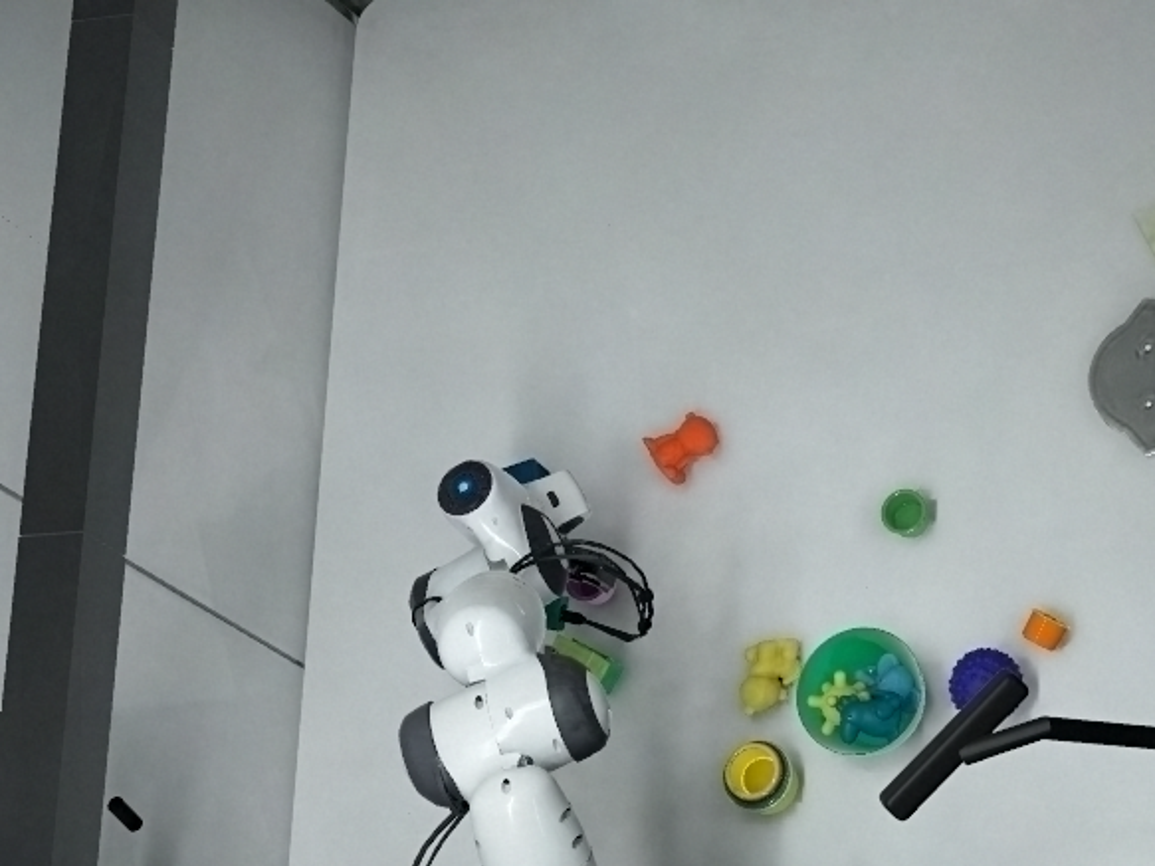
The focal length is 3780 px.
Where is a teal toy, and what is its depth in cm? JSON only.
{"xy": [886, 714], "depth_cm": 428.2}
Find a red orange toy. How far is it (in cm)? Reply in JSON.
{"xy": [668, 460], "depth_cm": 452.6}
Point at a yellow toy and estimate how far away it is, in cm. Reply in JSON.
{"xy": [763, 654], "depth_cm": 442.3}
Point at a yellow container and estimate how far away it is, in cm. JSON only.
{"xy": [751, 759], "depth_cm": 439.0}
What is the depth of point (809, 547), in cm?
447.7
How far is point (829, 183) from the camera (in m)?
4.608
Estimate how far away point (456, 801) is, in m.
3.831
